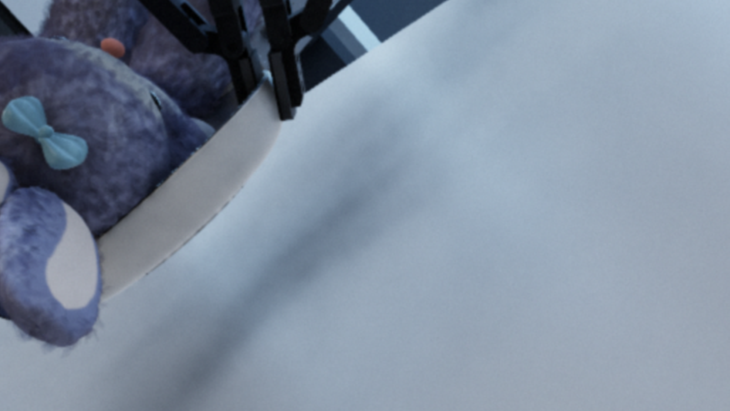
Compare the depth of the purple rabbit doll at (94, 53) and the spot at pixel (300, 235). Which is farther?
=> The spot at pixel (300, 235)
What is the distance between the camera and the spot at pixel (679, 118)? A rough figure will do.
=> About 47 cm
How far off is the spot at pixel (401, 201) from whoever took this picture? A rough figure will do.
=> About 64 cm
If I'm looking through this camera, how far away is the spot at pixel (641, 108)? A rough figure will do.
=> About 50 cm
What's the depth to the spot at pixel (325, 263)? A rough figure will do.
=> About 64 cm
